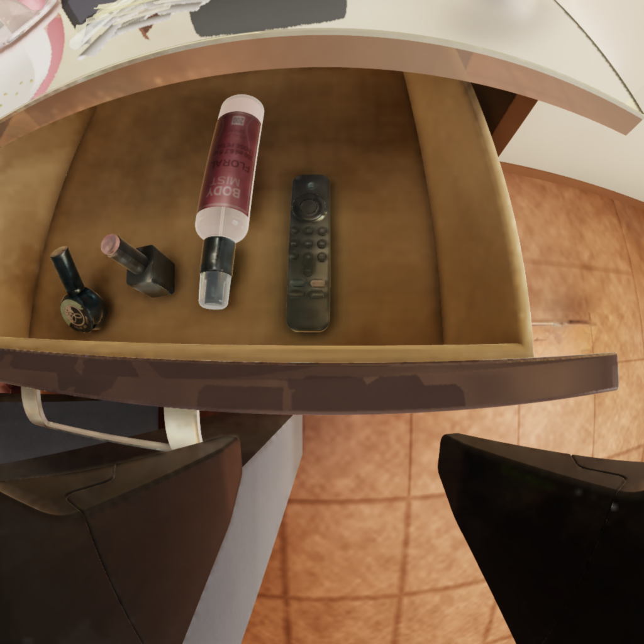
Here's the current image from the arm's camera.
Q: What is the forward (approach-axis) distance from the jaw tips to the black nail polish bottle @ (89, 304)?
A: 171 mm
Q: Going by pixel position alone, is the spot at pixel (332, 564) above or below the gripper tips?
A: below
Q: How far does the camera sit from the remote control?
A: 265 mm
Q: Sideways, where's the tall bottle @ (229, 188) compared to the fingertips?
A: 80 mm left
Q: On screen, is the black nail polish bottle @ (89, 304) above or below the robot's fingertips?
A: above
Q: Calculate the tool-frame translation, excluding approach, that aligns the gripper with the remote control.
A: 21 mm left / 91 mm up
